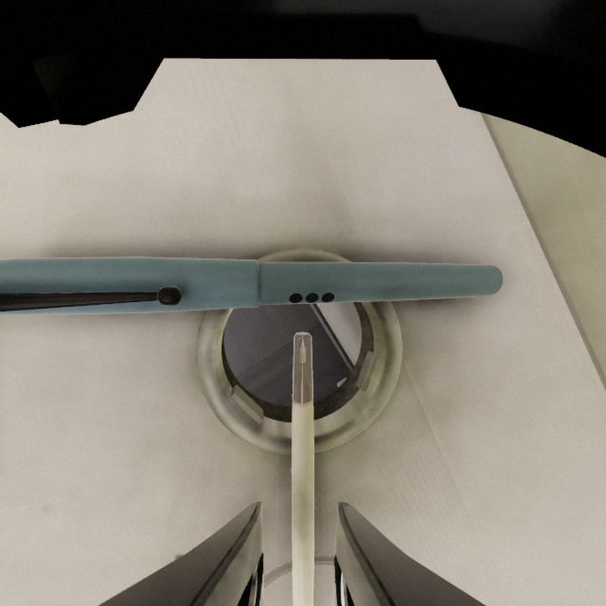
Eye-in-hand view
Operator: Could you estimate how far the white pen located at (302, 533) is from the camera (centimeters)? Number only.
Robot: 8.4
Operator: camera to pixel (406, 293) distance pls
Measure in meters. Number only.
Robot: 0.079
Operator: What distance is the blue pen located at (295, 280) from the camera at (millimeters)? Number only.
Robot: 72
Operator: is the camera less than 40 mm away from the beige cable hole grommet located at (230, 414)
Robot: No.
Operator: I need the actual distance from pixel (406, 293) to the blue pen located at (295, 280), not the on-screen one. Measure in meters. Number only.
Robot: 0.034
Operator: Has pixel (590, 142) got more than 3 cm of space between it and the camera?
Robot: No.
